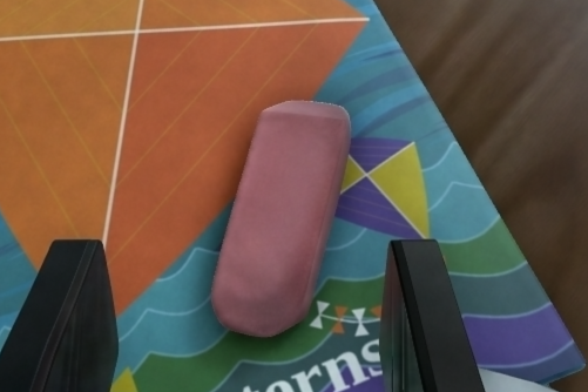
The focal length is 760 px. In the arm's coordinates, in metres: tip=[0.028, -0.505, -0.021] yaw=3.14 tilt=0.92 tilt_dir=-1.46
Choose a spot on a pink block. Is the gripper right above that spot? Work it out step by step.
Pink block: at (263, 268)
Going straight down, the gripper lands at: (287, 348)
Gap right in the picture ≈ -0.004 m
Gap up in the picture ≈ 0.015 m
Picture right, in the arm's axes = (cos(yaw), sin(yaw)) = (cos(3.14), sin(3.14)) = (-1.000, 0.002)
Picture up, in the arm's axes = (-sin(yaw), cos(yaw)) = (-0.002, -1.000)
Move = gap right × picture right + gap up × picture up = -0.004 × (-1.000, 0.002) + 0.015 × (-0.002, -1.000) = (0.004, -0.015) m
Target = tip + move = (0.028, -0.505) + (0.004, -0.015) = (0.032, -0.520) m
Distance to move = √(0.004² + (-0.015)²) = 0.016 m
Lined up (within 0.02 m)? 0.016 < 0.02, so yes
